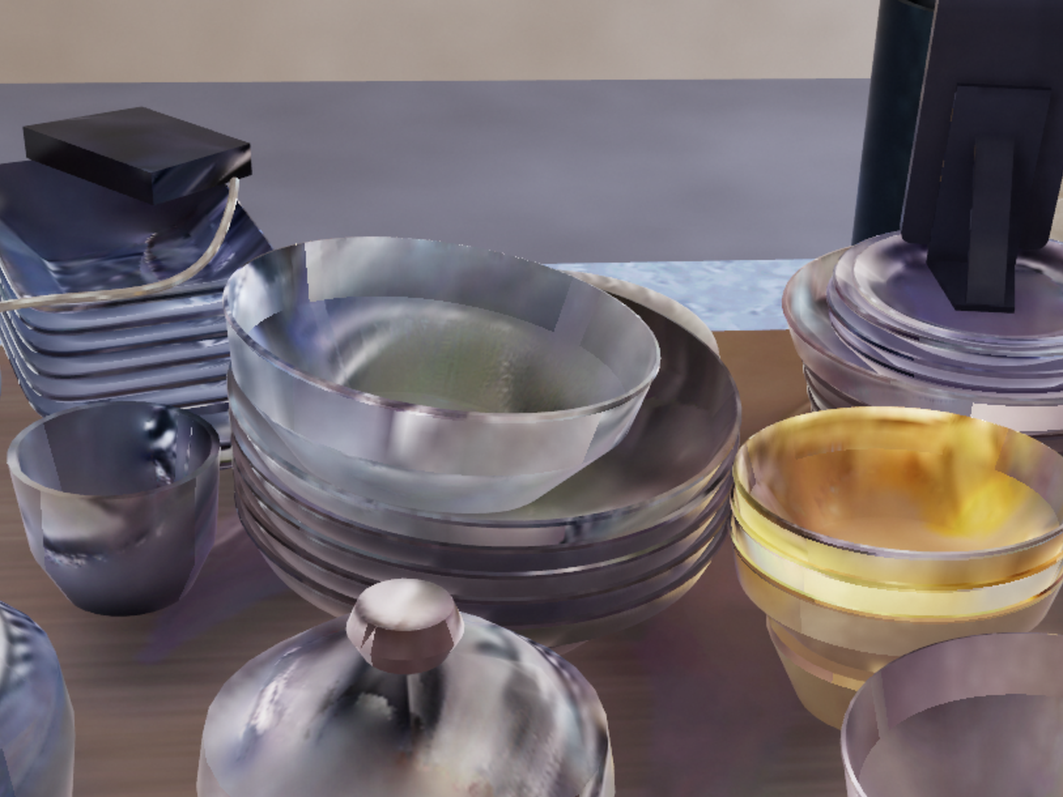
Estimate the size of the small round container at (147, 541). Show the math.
Real size ≈ 10.0 cm
Edge pixels: (114, 401), (114, 616)
Apparent size = 616 - 401 = 215 px
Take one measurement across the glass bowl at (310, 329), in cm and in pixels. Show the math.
Real size ≈ 15.8 cm
Edge pixels: (229, 341), (639, 410)
Apparent size = √((639 - 229)² + (410 - 341)²) = 416 px
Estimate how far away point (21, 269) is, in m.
0.912
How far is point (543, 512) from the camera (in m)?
0.802
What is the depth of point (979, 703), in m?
0.751
